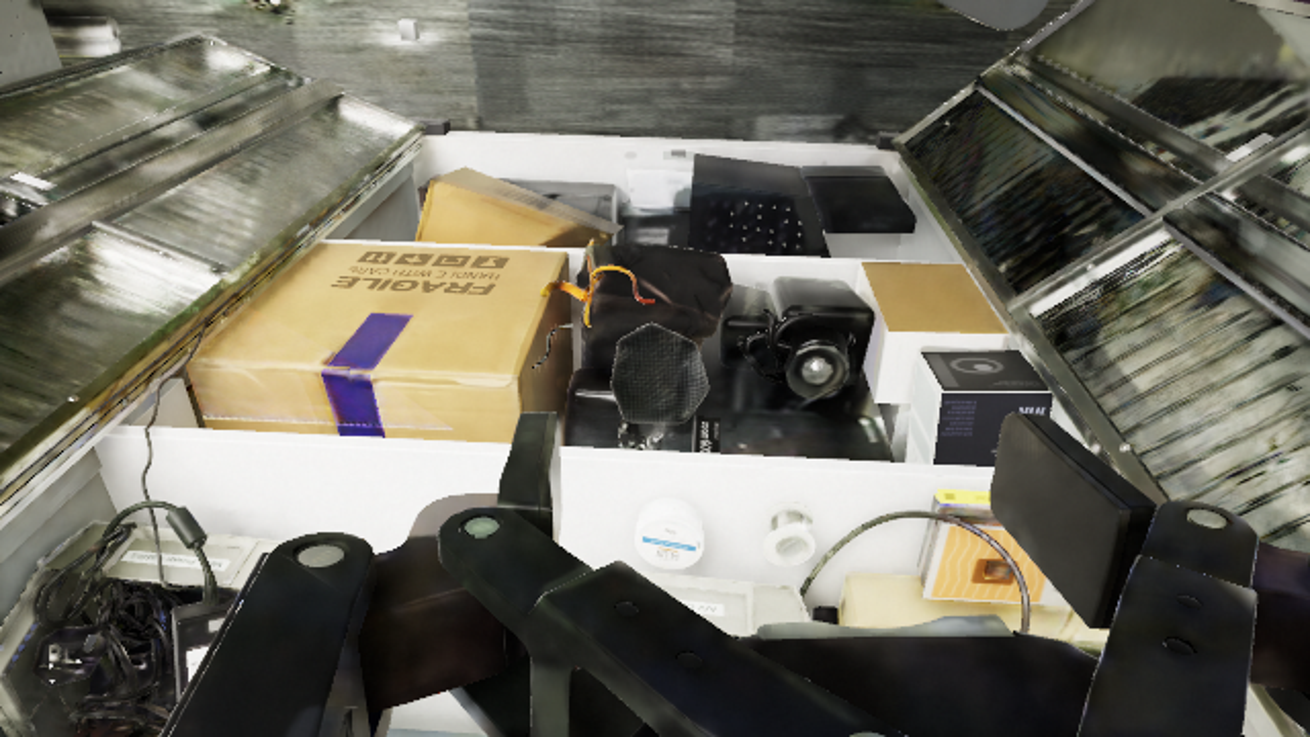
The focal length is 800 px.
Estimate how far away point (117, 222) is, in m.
0.874
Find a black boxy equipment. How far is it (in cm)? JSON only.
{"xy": [787, 328], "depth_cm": 90.4}
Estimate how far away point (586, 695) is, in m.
0.087
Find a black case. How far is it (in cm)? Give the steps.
Position in the image: (850, 207)
Edges: (857, 166), (857, 232)
Apparent size = 232 − 166 = 66 px
Real size ≈ 11.1 cm
Depth = focal length × real size ÷ apparent size = 800 × 11.1 ÷ 66 = 134.5 cm
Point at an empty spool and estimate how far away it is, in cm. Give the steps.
Position in the image: (791, 549)
Edges: (786, 501), (790, 564)
Apparent size = √((790 − 786)² + (564 − 501)²) = 63 px
Real size ≈ 5.2 cm
Depth = focal length × real size ÷ apparent size = 800 × 5.2 ÷ 63 = 66.0 cm
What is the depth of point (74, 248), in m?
0.812
